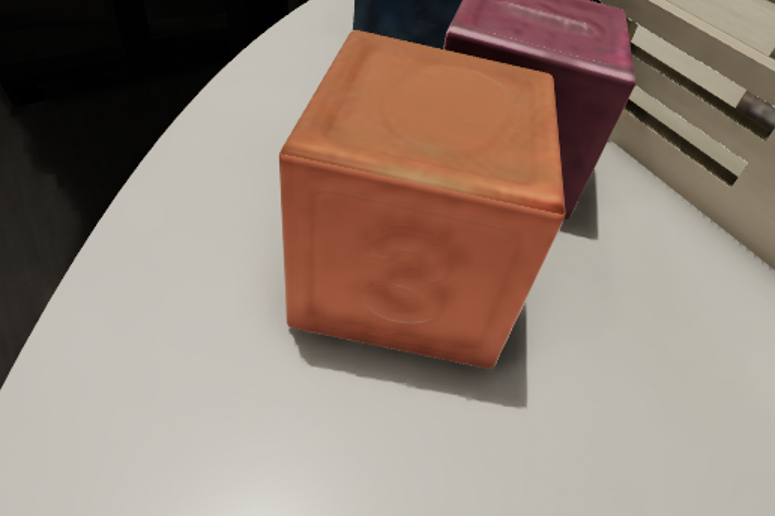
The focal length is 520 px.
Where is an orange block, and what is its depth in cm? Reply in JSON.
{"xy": [398, 174], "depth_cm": 9.2}
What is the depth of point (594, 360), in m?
0.137
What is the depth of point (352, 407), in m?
0.116
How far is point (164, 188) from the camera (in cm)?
15.3
